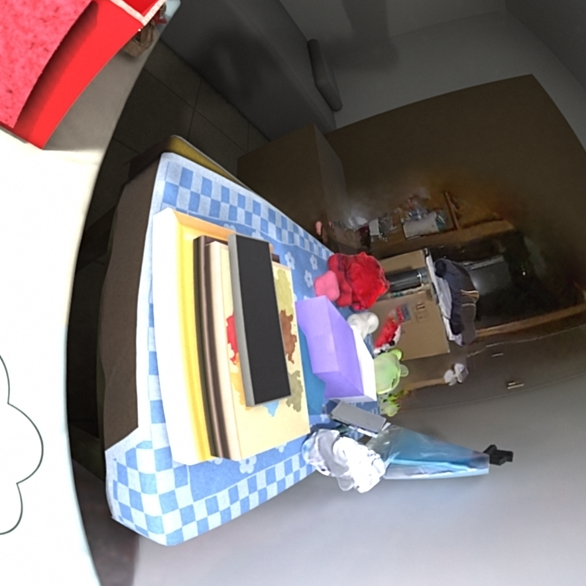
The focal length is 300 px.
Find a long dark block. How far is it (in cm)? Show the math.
Location: (244, 250)
Edge pixels: (244, 234), (269, 402)
Span in the image = √((269 - 244)² + (402 - 234)²) = 170 px
Actual span ≈ 16.0 cm
Distance = focal length × actual span / span in the image = 300 × 16.0 / 170 = 28.2 cm
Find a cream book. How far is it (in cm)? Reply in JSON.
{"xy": [246, 422], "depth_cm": 23.4}
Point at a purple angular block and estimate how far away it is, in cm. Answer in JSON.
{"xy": [317, 313], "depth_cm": 40.3}
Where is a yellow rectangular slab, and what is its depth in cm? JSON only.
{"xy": [181, 382], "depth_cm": 21.9}
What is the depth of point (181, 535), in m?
0.179
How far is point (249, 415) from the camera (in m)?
0.240
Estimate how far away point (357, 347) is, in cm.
46.6
